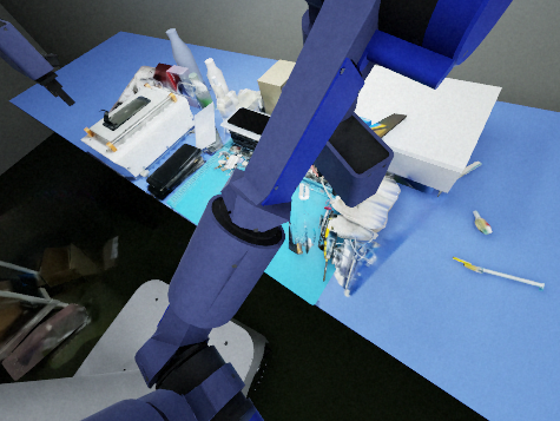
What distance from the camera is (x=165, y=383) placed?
216 millimetres

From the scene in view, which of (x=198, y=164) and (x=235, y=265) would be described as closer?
(x=235, y=265)

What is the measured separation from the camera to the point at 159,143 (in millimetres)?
659

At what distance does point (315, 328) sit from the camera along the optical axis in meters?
1.063

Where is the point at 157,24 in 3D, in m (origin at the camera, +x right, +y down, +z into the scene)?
(-0.635, -0.968, 1.230)

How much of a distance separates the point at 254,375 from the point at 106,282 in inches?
41.33

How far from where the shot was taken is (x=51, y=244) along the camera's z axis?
1.585m

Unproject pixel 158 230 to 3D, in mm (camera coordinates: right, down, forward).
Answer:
(-748, 120, 1488)

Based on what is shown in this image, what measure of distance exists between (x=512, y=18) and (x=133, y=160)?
3.523 feet

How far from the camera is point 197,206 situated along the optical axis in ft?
1.883

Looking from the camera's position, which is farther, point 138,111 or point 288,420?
point 288,420

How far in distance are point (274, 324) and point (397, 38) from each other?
1154 mm

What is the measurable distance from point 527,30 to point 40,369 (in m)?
2.284

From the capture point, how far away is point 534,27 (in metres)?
0.629

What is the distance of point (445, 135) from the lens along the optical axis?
41.1cm

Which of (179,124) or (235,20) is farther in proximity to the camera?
(235,20)

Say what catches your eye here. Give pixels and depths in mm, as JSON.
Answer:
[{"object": "translucent container", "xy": [223, 104], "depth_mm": 617}, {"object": "white sheet", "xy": [206, 117], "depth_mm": 687}, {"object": "white screen separator machine", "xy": [147, 129], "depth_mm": 622}, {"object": "flat tapered black slab", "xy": [395, 120], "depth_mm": 440}]

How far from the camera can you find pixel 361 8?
10.9cm
